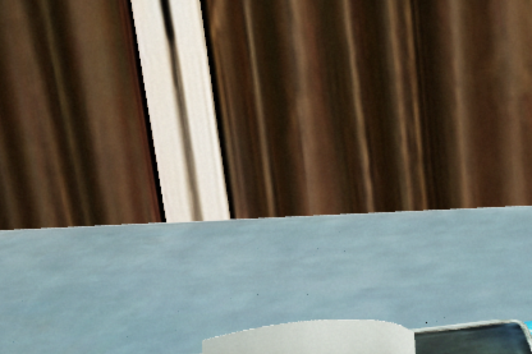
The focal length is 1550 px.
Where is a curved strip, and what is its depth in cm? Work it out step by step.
Position in the image: (275, 345)
Edge pixels: (202, 349), (414, 351)
Size in pixels = sqrt((414 - 202)**2 + (351 - 349)**2) = 212 px
Actual size ~ 7.0 cm
Distance = focal length * actual size / size in pixels = 1550 * 7.0 / 212 = 51.2 cm
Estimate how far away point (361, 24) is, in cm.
128.5
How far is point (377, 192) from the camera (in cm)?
133.8
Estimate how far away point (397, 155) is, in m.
1.325
